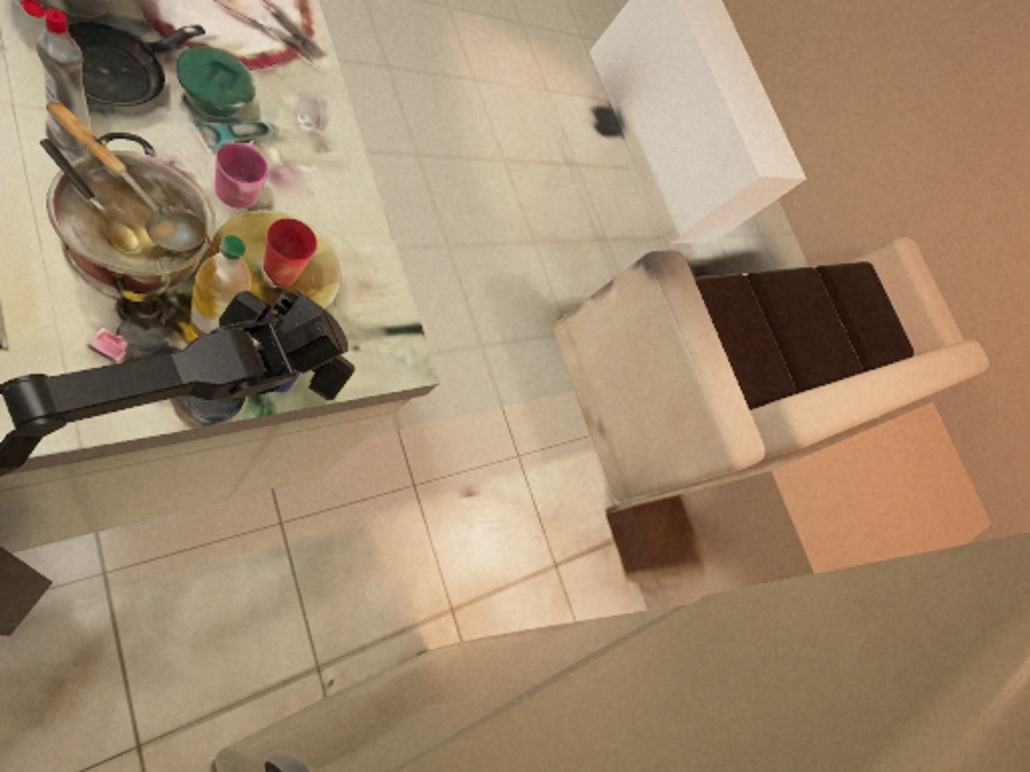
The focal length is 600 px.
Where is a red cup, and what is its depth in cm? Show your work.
Pixel: (290, 242)
Edge pixels: (265, 279), (303, 223)
Size in pixels = √((303 − 265)² + (279 − 223)²) = 68 px
Physical size ≈ 12.8 cm
Distance = focal length × physical size / size in pixels = 600 × 12.8 / 68 = 112.9 cm
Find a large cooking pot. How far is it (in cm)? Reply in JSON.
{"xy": [127, 276], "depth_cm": 94.1}
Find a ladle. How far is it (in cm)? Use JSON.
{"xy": [178, 220], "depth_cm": 100.0}
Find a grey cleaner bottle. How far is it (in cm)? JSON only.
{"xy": [55, 47], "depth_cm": 87.3}
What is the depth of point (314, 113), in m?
1.300
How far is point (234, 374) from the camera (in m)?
0.659
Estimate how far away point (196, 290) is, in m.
0.925
